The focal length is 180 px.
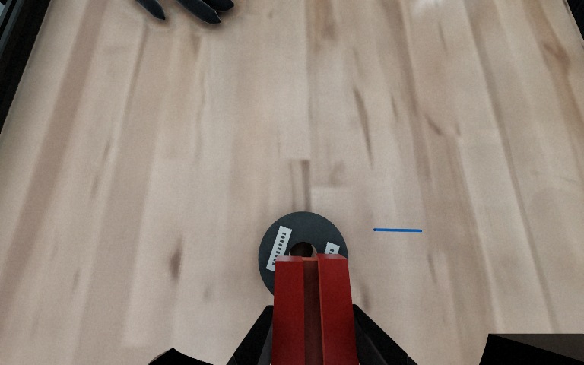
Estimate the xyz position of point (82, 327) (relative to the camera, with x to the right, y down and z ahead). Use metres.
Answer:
(-0.190, 0.131, 0.162)

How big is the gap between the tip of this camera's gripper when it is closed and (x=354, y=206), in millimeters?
111

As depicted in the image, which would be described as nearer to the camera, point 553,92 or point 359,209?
point 359,209

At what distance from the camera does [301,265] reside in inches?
3.85

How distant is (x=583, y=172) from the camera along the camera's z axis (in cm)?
19.4

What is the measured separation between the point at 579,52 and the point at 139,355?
1.962 ft

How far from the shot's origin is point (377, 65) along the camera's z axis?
0.224m

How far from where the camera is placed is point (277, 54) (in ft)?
0.746

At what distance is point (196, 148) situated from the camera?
20.0 cm

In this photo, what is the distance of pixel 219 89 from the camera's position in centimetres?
21.6

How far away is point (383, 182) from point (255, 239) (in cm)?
14.7

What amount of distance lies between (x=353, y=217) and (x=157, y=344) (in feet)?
0.700

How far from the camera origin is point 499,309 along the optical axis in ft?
0.544

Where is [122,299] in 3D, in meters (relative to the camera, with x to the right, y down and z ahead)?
(-0.158, 0.110, 0.167)

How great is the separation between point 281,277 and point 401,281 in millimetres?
139

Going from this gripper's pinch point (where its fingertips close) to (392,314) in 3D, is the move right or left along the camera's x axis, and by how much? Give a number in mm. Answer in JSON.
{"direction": "right", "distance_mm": 81}

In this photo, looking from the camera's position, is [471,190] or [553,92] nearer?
[471,190]

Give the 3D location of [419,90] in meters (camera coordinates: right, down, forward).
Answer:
(0.154, -0.111, 0.216)

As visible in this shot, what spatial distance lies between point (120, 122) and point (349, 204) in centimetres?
27.4

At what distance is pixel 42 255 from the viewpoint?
0.175 metres

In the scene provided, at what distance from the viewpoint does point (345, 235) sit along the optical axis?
0.180 metres

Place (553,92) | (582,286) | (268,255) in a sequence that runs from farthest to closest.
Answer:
(553,92) > (582,286) > (268,255)

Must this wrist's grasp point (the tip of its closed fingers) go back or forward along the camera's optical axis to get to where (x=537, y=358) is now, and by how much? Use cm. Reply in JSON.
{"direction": "back", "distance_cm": 9.3}

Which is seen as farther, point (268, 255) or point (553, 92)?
point (553, 92)

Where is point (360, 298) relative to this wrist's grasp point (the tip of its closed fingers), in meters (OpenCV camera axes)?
(0.052, 0.032, 0.064)

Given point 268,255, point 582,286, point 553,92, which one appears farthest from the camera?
point 553,92

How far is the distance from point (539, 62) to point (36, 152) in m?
0.606
